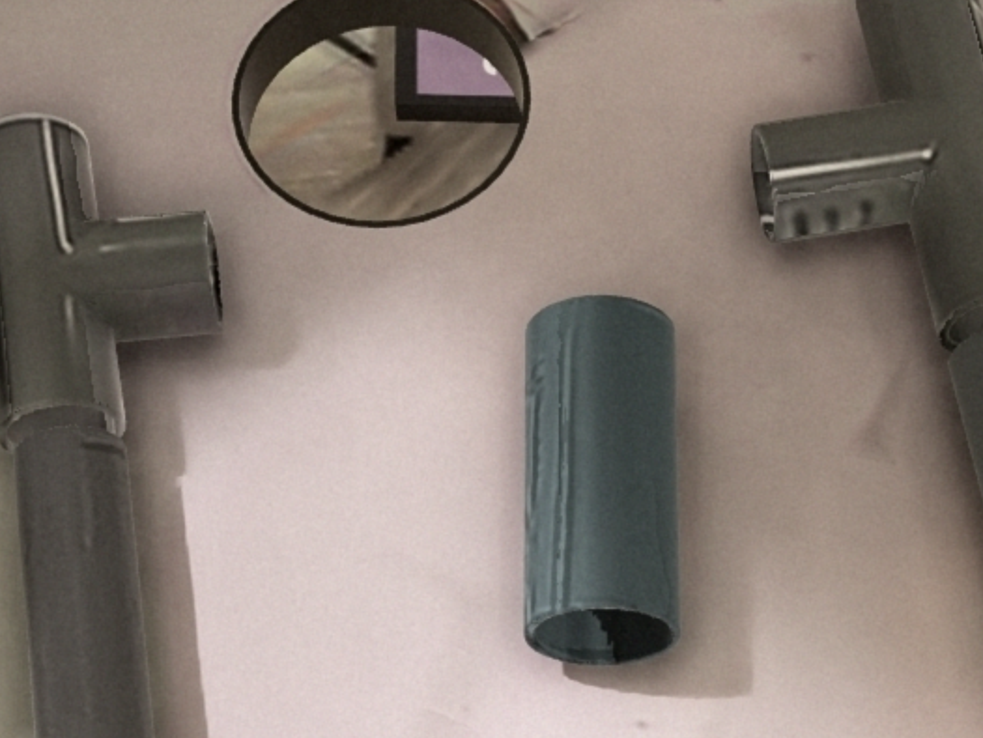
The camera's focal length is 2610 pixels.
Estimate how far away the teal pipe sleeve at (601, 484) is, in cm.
62.1
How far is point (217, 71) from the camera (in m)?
0.692
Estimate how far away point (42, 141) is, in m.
0.648
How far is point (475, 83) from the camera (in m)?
0.984
